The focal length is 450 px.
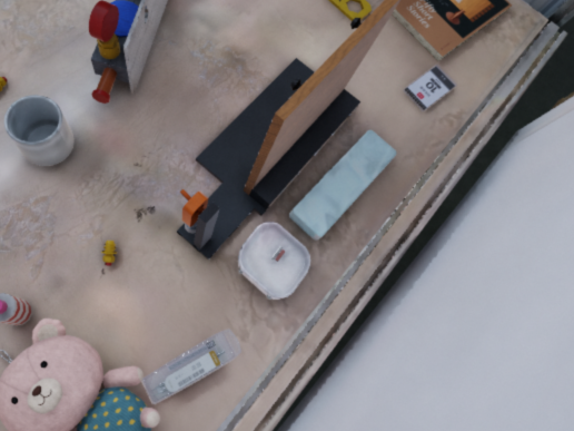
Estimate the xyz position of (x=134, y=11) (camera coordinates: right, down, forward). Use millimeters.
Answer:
(-228, -304, 648)

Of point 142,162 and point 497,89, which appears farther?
point 497,89

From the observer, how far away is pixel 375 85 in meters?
0.78

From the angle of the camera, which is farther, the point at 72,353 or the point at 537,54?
the point at 537,54

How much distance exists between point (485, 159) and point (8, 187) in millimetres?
1635

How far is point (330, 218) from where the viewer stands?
665 millimetres

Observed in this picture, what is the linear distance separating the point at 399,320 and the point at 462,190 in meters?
1.22

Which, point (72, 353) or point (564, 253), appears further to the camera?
point (72, 353)

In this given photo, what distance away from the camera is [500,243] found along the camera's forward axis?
55.9 cm

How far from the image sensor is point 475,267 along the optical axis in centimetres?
55.8

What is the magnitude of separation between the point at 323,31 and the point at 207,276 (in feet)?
1.54

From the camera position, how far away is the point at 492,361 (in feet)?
1.27

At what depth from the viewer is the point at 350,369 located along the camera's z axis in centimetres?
61.7

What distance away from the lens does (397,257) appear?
0.72 metres

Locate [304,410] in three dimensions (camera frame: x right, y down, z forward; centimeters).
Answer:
(2.2, 26.6, 63.3)

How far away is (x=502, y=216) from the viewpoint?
62.0 centimetres

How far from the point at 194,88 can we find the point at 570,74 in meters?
1.87
